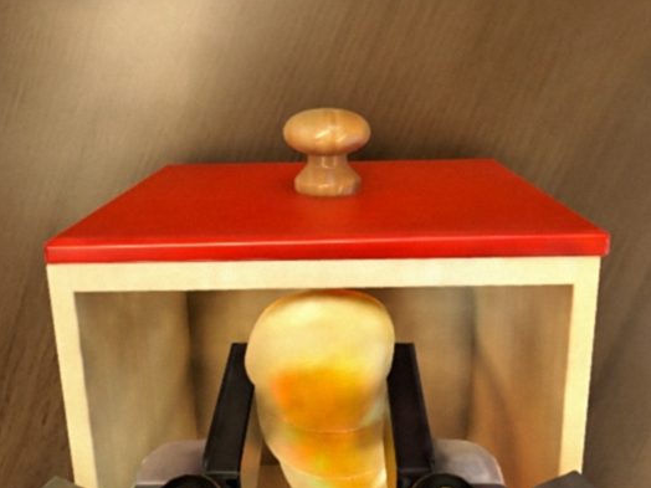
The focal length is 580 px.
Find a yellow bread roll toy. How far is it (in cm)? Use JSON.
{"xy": [302, 415], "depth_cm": 11.6}
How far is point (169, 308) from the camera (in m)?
0.187
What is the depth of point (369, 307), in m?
0.119
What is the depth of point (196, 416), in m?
0.218
